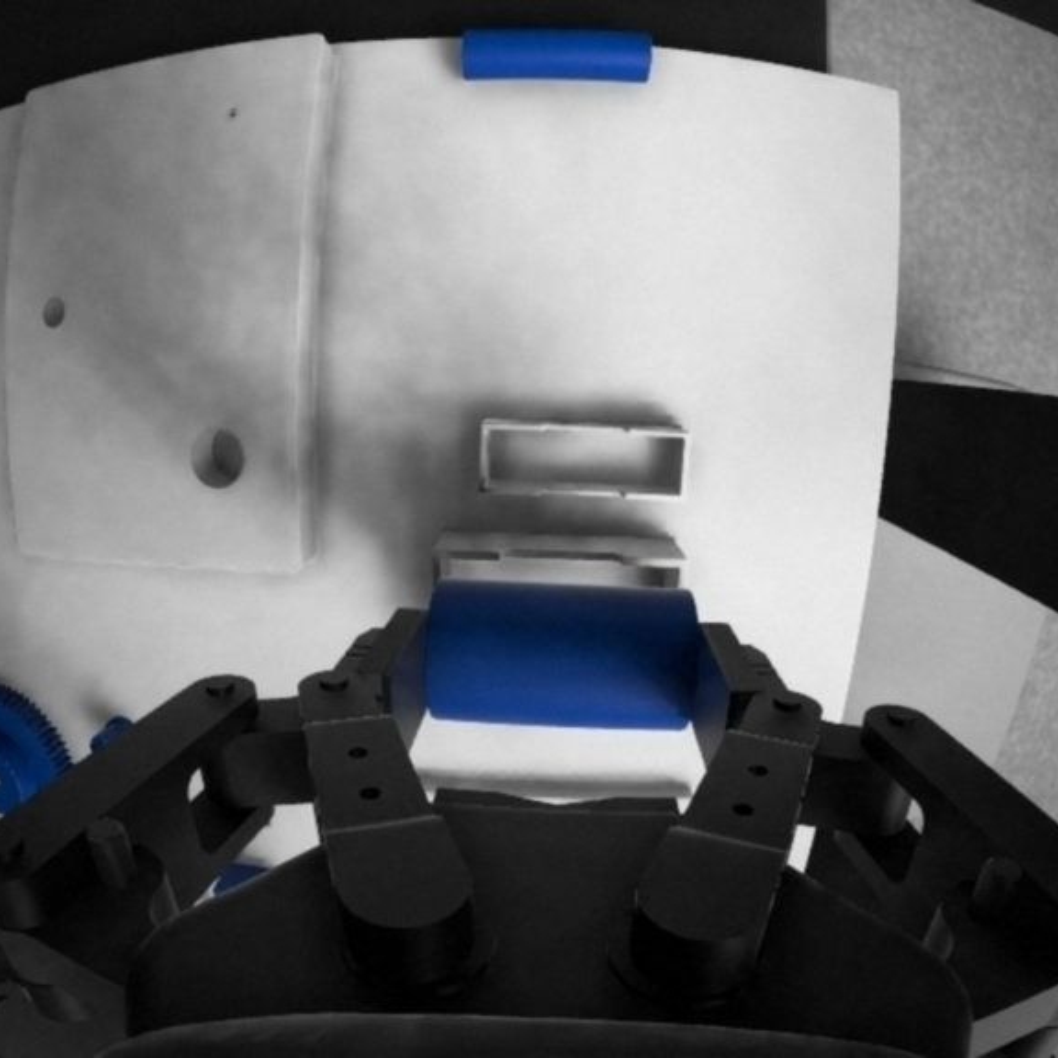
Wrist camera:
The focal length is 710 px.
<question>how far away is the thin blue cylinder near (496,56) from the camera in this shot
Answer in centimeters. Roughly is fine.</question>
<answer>15 cm</answer>
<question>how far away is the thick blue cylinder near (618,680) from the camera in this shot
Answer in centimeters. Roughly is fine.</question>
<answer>14 cm</answer>
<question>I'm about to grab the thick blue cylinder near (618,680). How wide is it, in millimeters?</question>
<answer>32 mm</answer>
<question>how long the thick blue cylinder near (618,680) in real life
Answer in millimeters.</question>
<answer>58 mm</answer>
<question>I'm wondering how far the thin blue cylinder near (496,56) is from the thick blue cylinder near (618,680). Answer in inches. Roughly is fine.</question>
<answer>6 in</answer>
